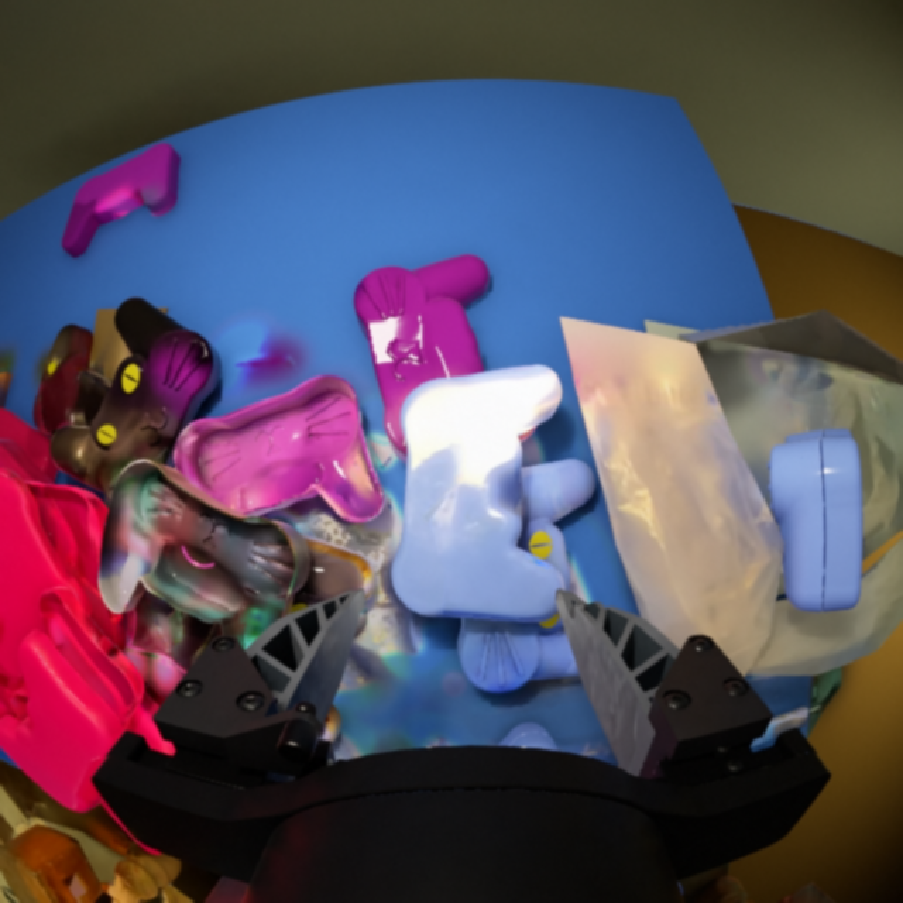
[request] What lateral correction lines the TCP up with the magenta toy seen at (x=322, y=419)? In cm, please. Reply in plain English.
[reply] Should be 7.8 centimeters left.
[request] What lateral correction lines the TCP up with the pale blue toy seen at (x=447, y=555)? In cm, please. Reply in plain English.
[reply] Should be 0.5 centimeters left.
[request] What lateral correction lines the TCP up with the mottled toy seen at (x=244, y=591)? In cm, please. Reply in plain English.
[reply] Should be 10.9 centimeters left.
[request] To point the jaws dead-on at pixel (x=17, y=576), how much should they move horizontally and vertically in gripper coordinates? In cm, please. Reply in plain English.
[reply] Go 26.2 centimeters left and 2.7 centimeters down.
